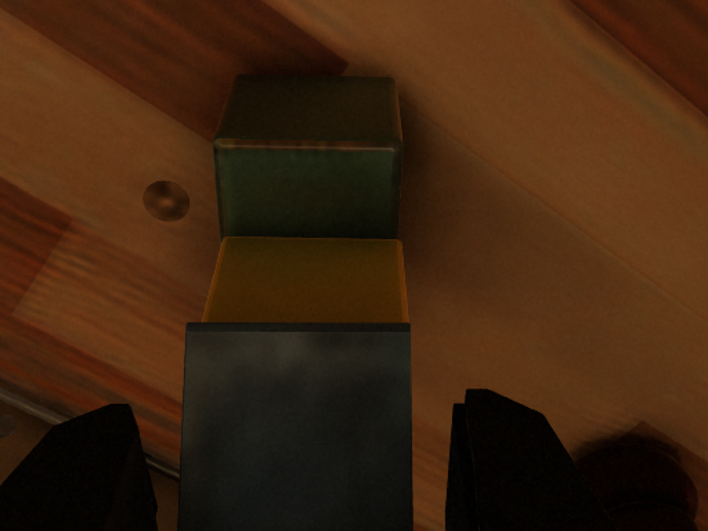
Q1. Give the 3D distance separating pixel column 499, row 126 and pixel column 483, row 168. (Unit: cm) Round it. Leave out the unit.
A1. 1

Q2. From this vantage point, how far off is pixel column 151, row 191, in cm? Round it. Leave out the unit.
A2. 16

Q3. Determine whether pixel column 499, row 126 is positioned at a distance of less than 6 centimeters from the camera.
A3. no

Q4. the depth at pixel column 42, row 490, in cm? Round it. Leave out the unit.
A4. 9

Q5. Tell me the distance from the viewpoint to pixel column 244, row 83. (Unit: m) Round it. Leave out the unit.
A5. 0.14

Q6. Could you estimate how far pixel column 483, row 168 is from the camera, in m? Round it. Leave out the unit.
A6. 0.16

